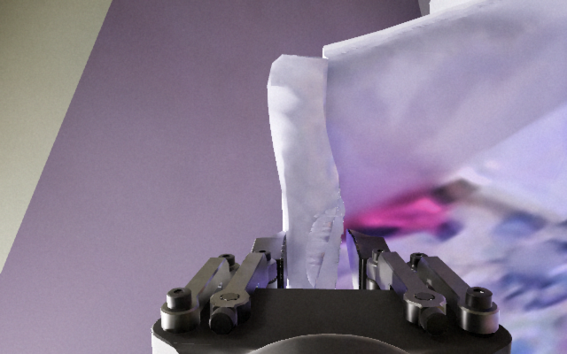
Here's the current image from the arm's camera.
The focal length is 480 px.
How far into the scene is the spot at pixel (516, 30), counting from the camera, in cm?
roughly 21.2 cm

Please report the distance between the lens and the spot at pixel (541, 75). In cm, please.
roughly 22.1 cm

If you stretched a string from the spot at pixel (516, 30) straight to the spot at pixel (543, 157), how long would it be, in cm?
roughly 7.0 cm

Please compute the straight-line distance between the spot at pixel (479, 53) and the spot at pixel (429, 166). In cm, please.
roughly 6.2 cm

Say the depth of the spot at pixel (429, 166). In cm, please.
roughly 25.1 cm

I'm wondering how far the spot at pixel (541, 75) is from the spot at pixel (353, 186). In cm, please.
roughly 10.3 cm

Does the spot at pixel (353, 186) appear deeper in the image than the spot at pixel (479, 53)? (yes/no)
yes

